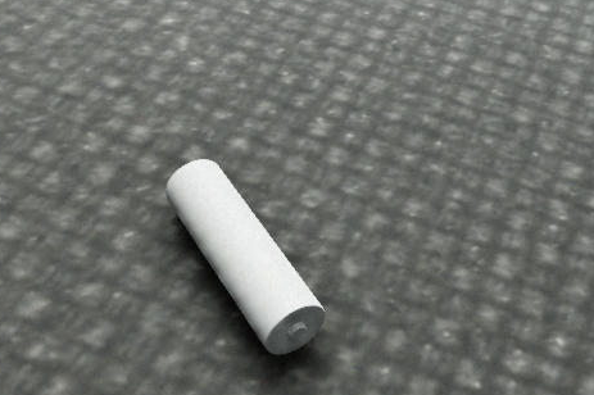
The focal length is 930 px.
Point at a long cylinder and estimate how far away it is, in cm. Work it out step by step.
Location: (207, 217)
Opposite edges: (216, 273), (270, 237)
Size in pixels = sqrt((270 - 216)^2 + (273 - 237)^2) = 65 px
Real size ≈ 1.4 cm
Distance = focal length * real size / size in pixels = 930 * 1.4 / 65 = 20.0 cm
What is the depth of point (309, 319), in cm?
19.5
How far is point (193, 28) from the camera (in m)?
0.282
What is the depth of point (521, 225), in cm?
23.4
